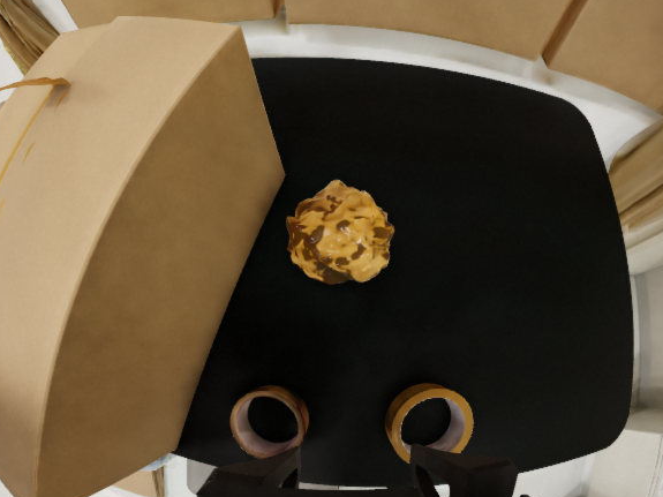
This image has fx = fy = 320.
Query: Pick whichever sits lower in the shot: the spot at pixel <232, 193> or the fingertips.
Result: the fingertips
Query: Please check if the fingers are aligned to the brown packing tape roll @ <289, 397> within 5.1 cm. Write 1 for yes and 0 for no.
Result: 0
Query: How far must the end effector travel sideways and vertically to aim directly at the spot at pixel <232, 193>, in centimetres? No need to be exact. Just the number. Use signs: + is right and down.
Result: [-12, -18]
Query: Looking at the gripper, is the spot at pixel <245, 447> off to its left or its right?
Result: left
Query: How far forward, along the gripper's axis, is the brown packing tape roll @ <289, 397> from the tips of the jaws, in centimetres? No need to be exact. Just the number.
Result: 17
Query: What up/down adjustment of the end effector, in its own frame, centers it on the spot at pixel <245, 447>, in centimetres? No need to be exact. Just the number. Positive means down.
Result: 9
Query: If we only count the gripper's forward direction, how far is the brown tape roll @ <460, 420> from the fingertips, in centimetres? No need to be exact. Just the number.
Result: 17
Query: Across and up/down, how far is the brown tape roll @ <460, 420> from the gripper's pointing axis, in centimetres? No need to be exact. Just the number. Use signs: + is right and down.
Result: [13, 7]
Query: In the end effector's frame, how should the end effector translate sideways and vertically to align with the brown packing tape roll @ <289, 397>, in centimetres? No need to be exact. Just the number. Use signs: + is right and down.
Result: [-6, 3]
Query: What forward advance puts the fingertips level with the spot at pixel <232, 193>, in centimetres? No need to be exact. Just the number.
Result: 13
